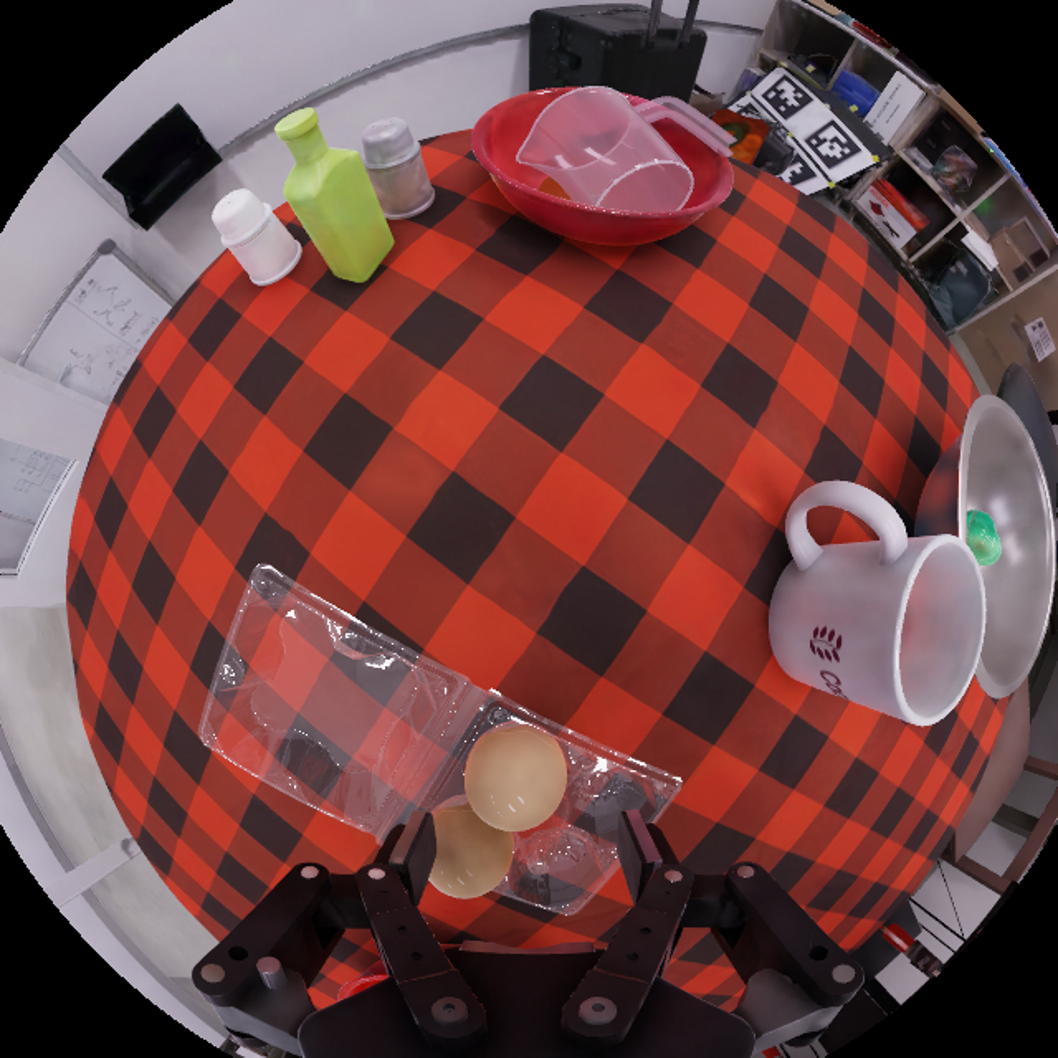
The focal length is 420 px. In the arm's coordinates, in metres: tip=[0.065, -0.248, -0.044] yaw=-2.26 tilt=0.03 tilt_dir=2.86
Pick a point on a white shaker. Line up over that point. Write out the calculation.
White shaker: pixel (258, 258)
Spot straight below the gripper: (526, 761)
Error right in the image ≈ -0.175 m
Error up in the image ≈ 0.295 m
Image right, in the arm's axes = (cos(yaw), sin(yaw)) = (cos(-2.26), sin(-2.26)) = (-0.636, -0.772)
Image up, in the arm's axes = (-sin(yaw), cos(yaw)) = (0.772, -0.636)
Move = error right · image right + error up · image up = -0.175 · (-0.636, -0.772) + 0.295 · (0.772, -0.636) = (0.339, -0.053) m
Goal = tip + move = (0.065, -0.248) + (0.339, -0.053) = (0.404, -0.301) m
Distance to move = √(0.339² + (-0.053)²) = 0.343 m
Lined up before the move (within 0.02 m)? 0.343 ≥ 0.02, so no
